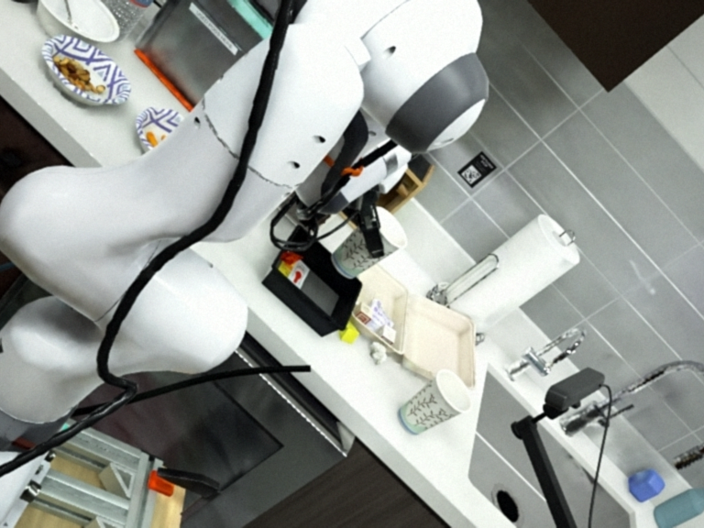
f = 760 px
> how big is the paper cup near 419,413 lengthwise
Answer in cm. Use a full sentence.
The actual length of the paper cup near 419,413 is close to 13 cm.
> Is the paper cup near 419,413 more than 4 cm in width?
Yes.
